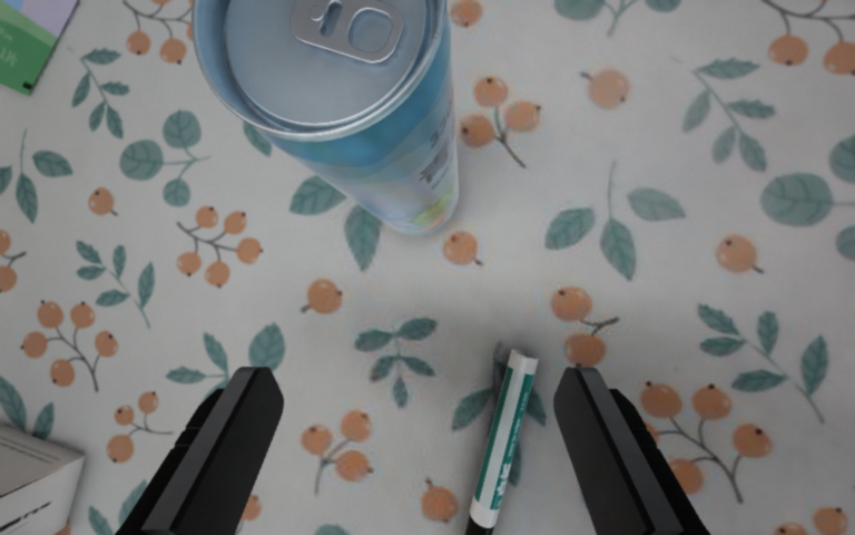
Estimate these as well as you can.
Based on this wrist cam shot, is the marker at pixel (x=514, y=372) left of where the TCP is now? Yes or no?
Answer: No
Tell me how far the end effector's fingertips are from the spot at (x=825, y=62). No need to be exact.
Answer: Distance is 30 cm.
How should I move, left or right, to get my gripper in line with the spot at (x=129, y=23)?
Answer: Easy: left.
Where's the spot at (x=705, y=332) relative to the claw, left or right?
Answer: That's right.
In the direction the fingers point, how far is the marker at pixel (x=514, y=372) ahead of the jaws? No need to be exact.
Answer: The marker at pixel (x=514, y=372): 5 cm.
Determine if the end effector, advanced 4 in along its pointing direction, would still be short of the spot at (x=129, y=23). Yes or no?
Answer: Yes
